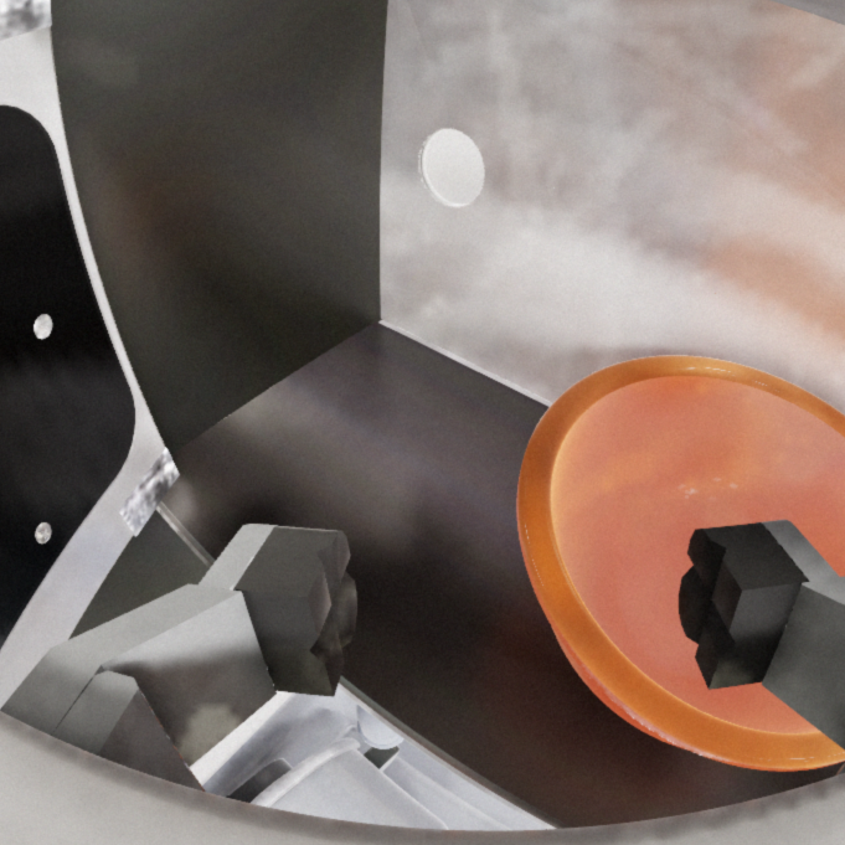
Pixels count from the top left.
Looking down the gripper's axis, the fingertips are behind the spot at column 650, row 661 by 0.031 m.
Measured against the claw, the spot at column 650, row 661 lies right.
Straight-line range from the fingertips to the spot at column 840, row 125: 0.126 m.
To line the gripper up with the spot at column 650, row 661 in its own frame, it must move 0.056 m down.
